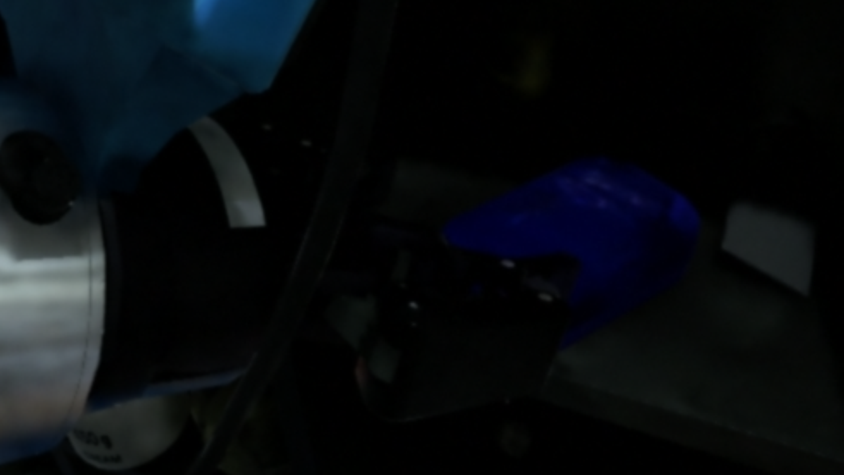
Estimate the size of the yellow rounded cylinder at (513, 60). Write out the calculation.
Physical size: about 7.4 cm
Edge pixels: (513, 5), (513, 139)
Size in pixels = 139 - 5 = 134 px
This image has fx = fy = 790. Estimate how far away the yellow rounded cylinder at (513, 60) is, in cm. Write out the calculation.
Distance = focal length * physical size / size in pixels = 790 * 7.4 / 134 = 43.6 cm
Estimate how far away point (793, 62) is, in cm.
40.2
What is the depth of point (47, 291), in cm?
14.9
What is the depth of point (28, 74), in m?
0.18
